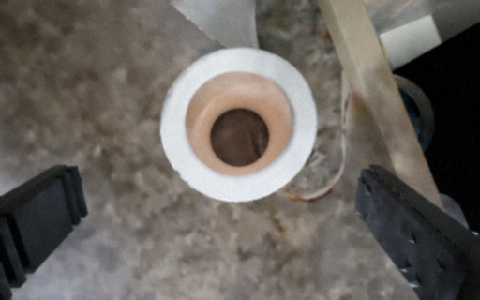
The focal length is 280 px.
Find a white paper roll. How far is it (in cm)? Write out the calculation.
Pixel: (215, 78)
Edge pixels: (164, 100), (314, 100)
Size in pixels = 314 - 164 = 150 px
True size ~ 6.7 cm
Depth = focal length * true size / size in pixels = 280 * 6.7 / 150 = 12.5 cm
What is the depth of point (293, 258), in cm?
21.9
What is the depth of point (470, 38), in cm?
59.3
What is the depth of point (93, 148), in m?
0.222
